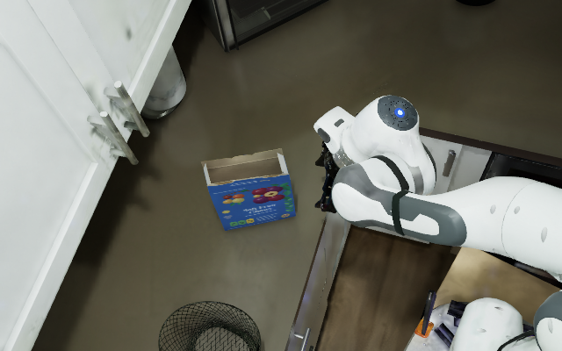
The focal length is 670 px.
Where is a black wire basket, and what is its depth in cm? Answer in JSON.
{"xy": [221, 325], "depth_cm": 145.2}
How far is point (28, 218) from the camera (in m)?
0.945
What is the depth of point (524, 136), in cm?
158.6
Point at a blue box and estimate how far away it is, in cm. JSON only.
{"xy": [255, 201], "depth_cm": 143.0}
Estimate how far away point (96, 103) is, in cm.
102.4
